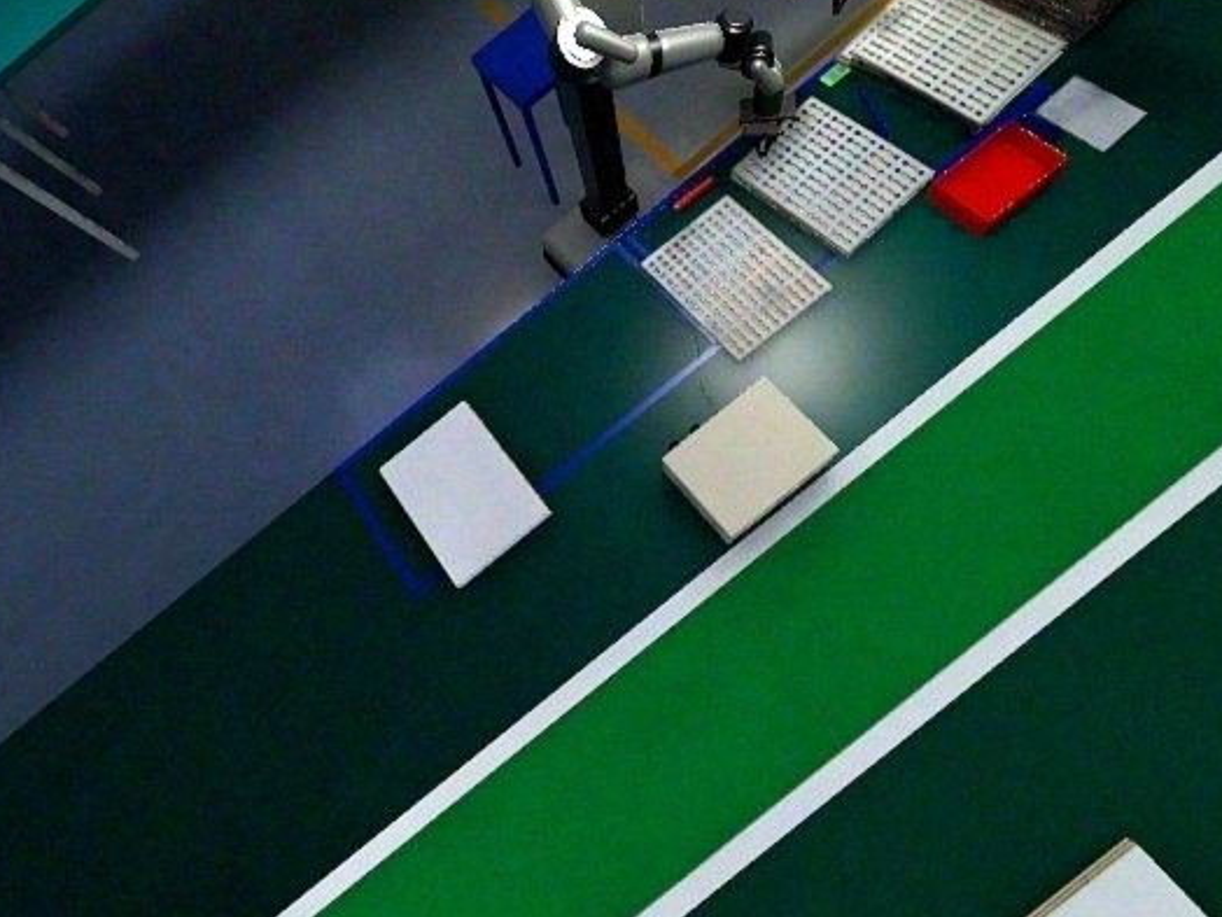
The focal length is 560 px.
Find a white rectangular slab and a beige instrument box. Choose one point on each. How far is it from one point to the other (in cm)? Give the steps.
White rectangular slab: pixel (791, 285), depth ≈ 113.2 cm
Beige instrument box: pixel (735, 444), depth ≈ 99.8 cm
Offset across the image ≈ 35.8 cm
Depth offset = 113.2 - 99.8 = 13.4 cm
Distance = √(offset across the image² + depth offset²) = √(35.8² + 13.4²) = 38.2 cm
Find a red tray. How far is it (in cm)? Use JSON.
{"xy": [985, 187], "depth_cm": 110.7}
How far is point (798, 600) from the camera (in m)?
1.003
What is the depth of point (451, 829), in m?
1.032
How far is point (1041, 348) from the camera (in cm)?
102.0
